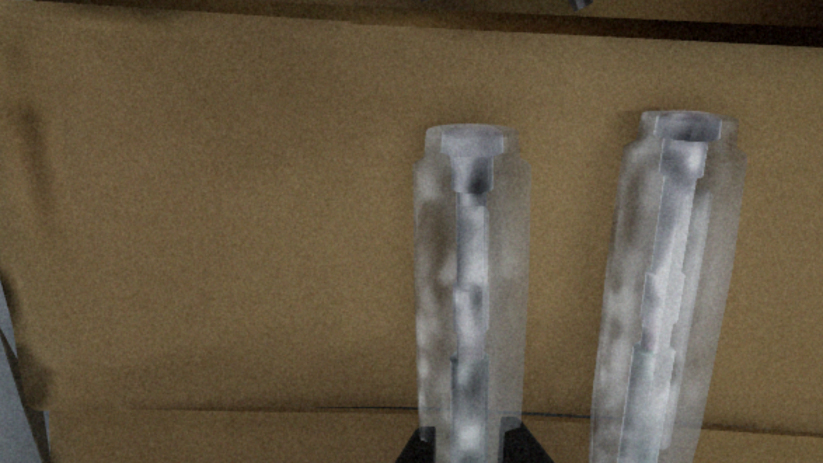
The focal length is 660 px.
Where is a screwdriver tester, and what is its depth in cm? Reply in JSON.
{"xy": [495, 188], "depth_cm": 8.5}
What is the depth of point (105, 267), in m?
0.109
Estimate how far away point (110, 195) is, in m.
0.104
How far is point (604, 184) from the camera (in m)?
0.102
